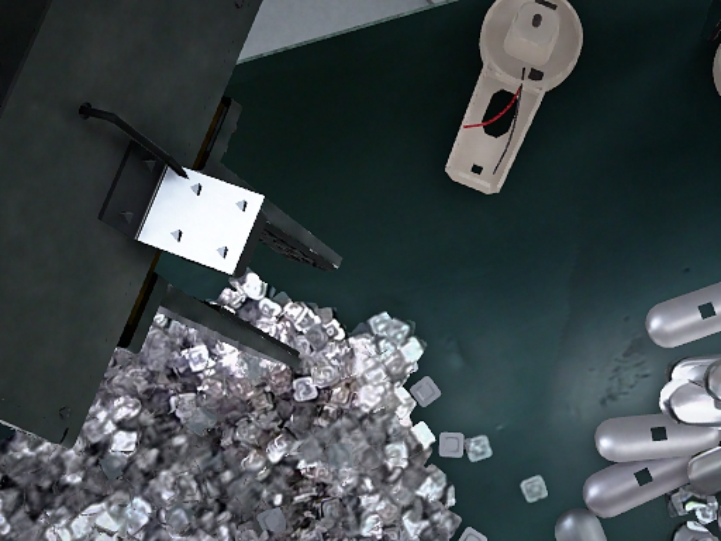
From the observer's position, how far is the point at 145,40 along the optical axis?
61.1cm

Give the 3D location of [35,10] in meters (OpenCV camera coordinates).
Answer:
(-0.096, -0.077, 0.580)

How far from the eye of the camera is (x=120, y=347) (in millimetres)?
639

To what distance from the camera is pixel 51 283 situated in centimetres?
60.1

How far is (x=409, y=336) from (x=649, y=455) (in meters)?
0.114

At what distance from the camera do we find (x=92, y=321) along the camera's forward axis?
618mm

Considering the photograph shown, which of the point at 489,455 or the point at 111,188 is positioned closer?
the point at 111,188

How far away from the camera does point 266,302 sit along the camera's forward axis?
0.846 meters

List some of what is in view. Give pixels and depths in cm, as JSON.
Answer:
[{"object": "oval cover", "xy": [679, 393], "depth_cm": 83.5}]

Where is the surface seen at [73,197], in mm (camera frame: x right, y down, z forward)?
(-88, -22, 601)

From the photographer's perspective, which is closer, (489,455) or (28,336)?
(28,336)

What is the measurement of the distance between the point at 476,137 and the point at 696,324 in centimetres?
12.4

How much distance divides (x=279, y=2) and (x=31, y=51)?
693mm

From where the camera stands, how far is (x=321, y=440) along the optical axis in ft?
2.691

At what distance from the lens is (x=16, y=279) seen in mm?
589

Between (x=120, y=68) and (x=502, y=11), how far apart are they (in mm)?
290

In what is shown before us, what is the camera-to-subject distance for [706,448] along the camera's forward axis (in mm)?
833
